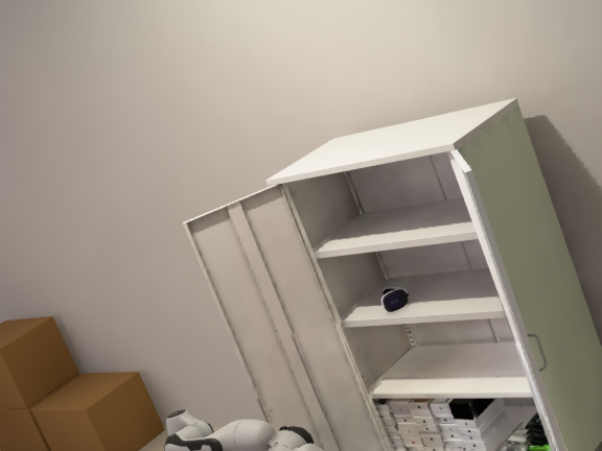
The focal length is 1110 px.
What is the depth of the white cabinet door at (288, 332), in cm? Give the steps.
Physical size ≈ 35.9 cm
Opposite edges: (237, 353), (332, 316)
Size in the image = sqrt((332 - 237)^2 + (353 - 316)^2) = 102 px
Distance = focal length * physical size / size in the image = 1110 * 35.9 / 102 = 390.7 cm
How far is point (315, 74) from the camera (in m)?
4.097
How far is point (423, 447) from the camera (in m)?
3.986
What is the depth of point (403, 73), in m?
3.848
